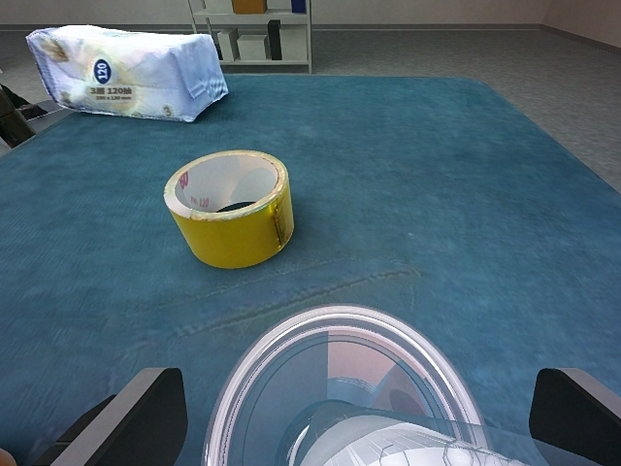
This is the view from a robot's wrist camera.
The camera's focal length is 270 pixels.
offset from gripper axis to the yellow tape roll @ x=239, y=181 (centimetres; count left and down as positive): [8.9, -4.9]
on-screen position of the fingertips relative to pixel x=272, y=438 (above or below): above
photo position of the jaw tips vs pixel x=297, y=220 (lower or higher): lower
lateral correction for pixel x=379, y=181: right
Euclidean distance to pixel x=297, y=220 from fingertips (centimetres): 18.9
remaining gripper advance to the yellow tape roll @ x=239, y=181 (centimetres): 19.3
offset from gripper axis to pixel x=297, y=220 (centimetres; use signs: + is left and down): [3.4, -1.3]
